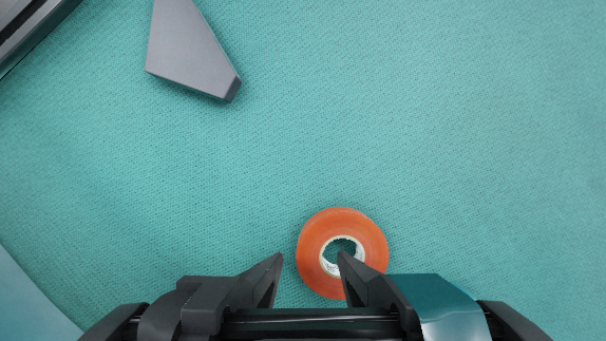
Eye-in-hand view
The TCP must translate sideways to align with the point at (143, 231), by 14.8 cm left.
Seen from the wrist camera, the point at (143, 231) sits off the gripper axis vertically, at 1.6 cm up.
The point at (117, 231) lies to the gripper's left.
